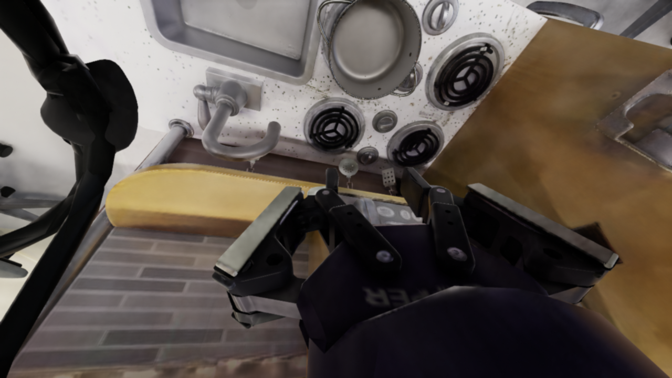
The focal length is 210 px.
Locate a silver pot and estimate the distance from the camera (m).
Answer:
[380, 48], 0.348 m

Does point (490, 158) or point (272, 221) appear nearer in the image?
point (272, 221)

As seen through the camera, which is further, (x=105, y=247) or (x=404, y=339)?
(x=105, y=247)

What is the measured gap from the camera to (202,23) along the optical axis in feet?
1.244

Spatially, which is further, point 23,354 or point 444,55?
point 444,55

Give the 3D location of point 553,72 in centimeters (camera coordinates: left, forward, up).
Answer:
(-33.5, 33.1, 18.0)

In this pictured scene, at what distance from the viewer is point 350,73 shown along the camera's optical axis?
0.373m

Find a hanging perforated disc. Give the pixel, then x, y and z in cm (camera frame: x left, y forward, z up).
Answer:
[351, 161], at (-3.4, 46.6, 6.0)

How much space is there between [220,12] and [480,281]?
51.2 centimetres

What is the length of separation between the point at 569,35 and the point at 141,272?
2.198 feet

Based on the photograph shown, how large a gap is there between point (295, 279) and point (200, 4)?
491mm

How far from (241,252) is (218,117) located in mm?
305

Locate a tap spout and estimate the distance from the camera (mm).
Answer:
[214, 148], 272 mm

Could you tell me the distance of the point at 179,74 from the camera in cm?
37.6

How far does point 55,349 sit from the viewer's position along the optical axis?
200 mm

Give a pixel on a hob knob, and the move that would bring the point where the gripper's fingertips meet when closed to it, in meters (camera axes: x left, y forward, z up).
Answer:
[447,10], offset (-0.138, 0.147, 0.254)

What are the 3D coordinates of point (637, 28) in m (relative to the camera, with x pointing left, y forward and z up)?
(-1.083, 0.771, 0.578)

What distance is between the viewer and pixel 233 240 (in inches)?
12.53

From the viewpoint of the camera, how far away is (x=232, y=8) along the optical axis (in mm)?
367

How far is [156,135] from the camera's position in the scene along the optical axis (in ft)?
3.539

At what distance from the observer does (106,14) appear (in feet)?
1.026

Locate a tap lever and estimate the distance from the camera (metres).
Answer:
(203, 93), 0.352 metres
